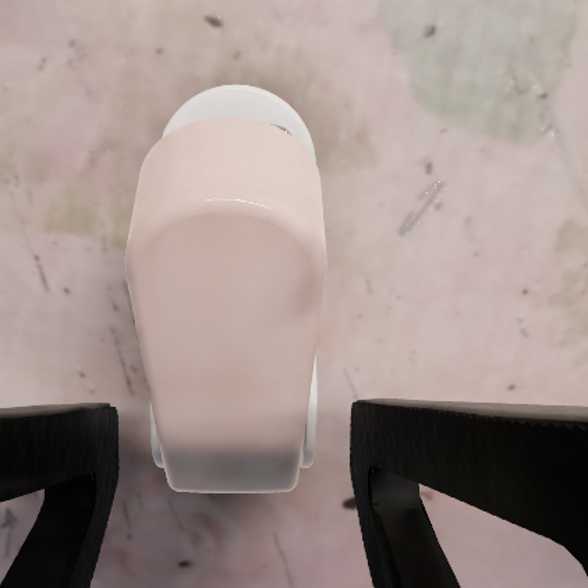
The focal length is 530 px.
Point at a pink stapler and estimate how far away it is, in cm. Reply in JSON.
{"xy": [211, 305], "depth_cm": 5.4}
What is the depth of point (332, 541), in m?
0.123
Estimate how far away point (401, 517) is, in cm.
7.2
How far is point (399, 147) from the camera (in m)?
0.098
